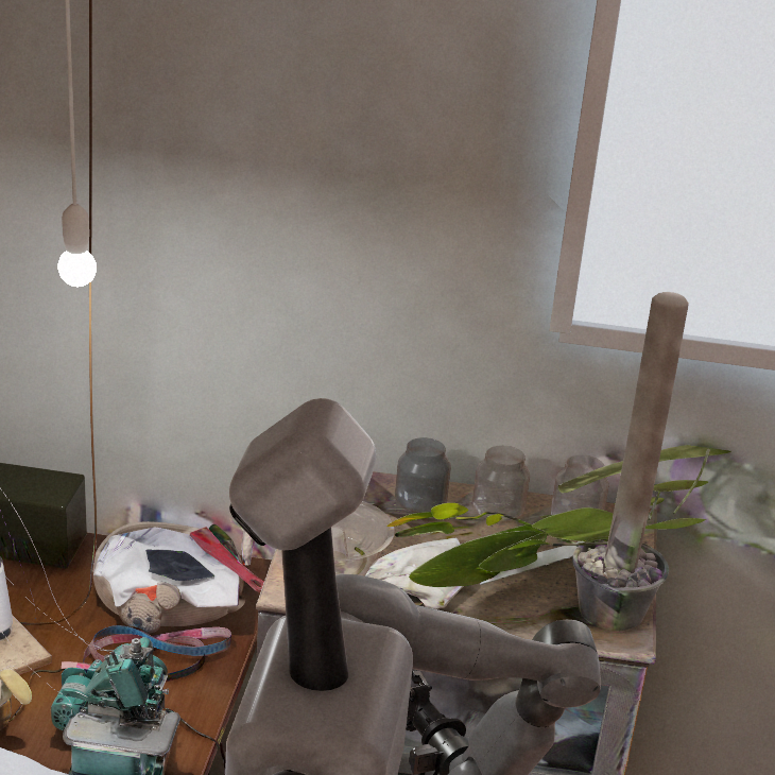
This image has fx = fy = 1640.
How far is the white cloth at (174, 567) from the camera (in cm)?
313.3
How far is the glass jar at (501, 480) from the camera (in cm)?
315.6
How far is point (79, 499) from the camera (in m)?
3.31
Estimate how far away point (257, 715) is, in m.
1.99
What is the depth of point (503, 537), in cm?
297.9
